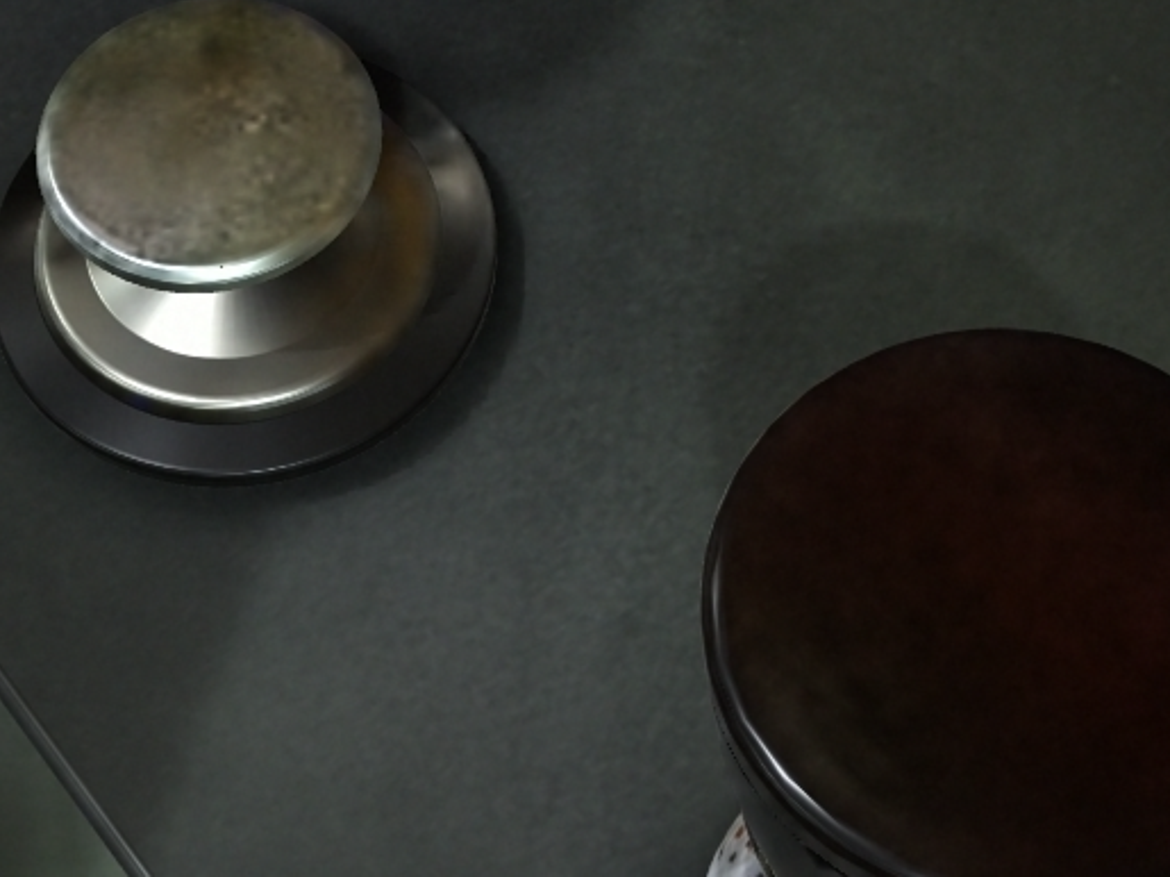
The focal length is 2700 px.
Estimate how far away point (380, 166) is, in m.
0.431
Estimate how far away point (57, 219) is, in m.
0.399
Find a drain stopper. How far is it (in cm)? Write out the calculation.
Location: (280, 337)
Edges: (134, 474), (349, 45)
Size in pixels = sqrt((349 - 134)^2 + (474 - 45)^2) = 480 px
Physical size: about 7.3 cm
Distance from the camera = focal length * physical size / size in pixels = 2700 * 7.3 / 480 = 41.1 cm
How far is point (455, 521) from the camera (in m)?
0.422
